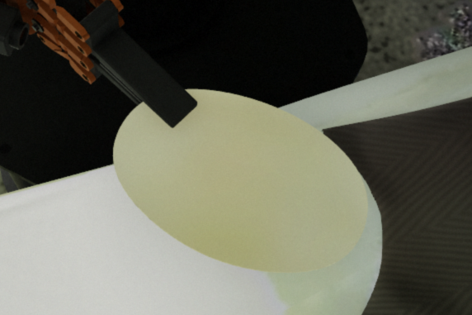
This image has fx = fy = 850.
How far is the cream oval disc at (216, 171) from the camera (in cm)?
50.1
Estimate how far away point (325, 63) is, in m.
0.982
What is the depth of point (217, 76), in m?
0.977
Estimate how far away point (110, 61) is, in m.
0.506
